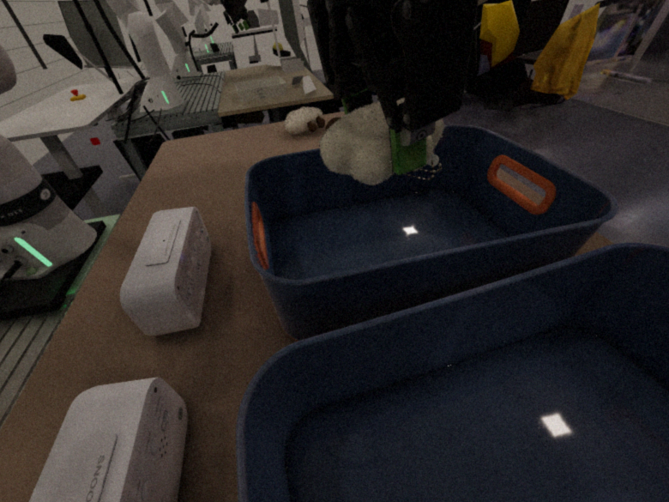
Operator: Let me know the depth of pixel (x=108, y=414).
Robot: 5.7 in
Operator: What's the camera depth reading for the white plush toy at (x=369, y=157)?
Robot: 7.8 in
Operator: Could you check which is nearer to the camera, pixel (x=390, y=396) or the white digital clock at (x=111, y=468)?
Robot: the white digital clock at (x=111, y=468)
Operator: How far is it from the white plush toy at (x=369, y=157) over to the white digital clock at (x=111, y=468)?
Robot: 9.1 in
